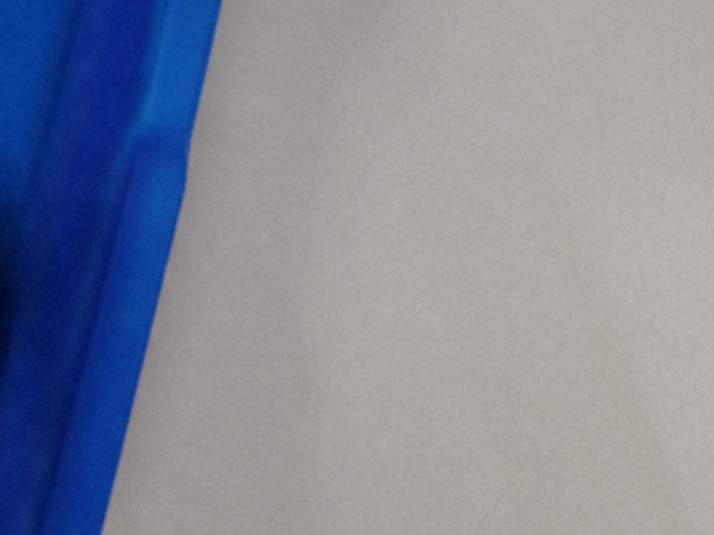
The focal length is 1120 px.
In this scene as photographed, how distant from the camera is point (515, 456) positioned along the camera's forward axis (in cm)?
32.1

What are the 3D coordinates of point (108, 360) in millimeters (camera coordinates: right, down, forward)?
(-47, 17, 209)

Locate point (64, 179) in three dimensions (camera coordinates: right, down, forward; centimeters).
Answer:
(-6.8, -2.0, 25.4)

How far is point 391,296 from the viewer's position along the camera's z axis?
0.313 m

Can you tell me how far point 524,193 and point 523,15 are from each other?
5.4 centimetres

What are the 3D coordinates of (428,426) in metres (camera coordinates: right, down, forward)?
(0.019, 0.043, 0.314)

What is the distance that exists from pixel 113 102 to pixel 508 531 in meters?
0.163

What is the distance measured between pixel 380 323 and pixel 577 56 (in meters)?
0.102

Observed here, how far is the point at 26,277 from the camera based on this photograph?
0.263 metres

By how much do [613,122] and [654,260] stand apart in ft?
0.139

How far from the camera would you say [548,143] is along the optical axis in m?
0.334

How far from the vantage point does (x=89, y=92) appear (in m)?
0.254

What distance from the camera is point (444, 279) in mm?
319

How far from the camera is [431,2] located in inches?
12.82

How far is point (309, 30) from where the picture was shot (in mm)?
313

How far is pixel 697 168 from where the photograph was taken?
349 millimetres
